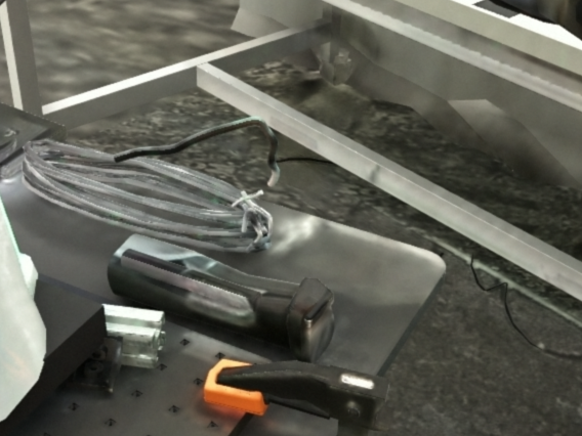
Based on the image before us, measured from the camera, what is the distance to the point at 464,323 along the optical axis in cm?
177.1

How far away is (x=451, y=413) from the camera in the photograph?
157.8 centimetres

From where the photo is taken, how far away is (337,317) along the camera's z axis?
0.631 m

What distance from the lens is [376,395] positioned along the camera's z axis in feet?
1.656

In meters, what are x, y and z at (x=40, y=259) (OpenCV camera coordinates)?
(-0.178, 0.030, 0.679)

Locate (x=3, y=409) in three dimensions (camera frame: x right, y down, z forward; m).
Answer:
(-0.140, 0.094, 0.464)

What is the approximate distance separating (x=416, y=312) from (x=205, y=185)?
0.601 feet

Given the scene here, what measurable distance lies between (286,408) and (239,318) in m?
0.064

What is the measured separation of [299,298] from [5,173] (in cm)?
30.3

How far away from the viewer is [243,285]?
600mm

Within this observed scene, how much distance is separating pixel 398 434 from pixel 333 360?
3.243 ft

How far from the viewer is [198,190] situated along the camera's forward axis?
71.7 centimetres

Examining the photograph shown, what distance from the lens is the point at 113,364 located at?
0.542 m

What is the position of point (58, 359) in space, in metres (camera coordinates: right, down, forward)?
(-0.124, 0.076, 0.511)

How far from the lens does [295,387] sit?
52.3 centimetres

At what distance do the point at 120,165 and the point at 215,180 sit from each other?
8.5cm

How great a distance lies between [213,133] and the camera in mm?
586
